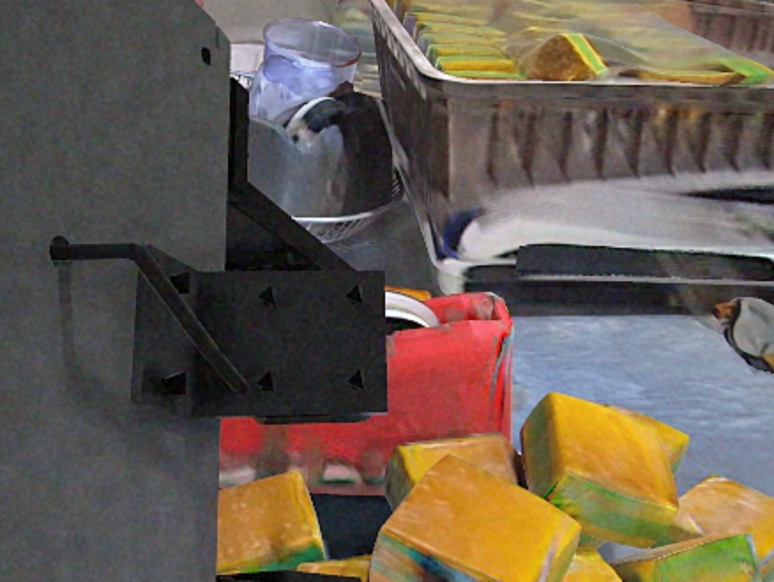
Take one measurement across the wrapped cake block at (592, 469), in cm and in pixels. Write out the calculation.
Physical size ≈ 9.3 cm
Endpoints: (519, 445), (678, 498)
Size in the image = √((678 − 519)² + (498 − 445)²) = 168 px
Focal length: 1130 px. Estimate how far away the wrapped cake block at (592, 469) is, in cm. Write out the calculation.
Depth = focal length × physical size / size in the image = 1130 × 9.3 / 168 = 62.6 cm
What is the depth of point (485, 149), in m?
0.92
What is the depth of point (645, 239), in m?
1.00
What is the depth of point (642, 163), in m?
0.96
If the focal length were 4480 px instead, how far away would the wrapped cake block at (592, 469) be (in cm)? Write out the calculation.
Depth = focal length × physical size / size in the image = 4480 × 9.3 / 168 = 248.0 cm
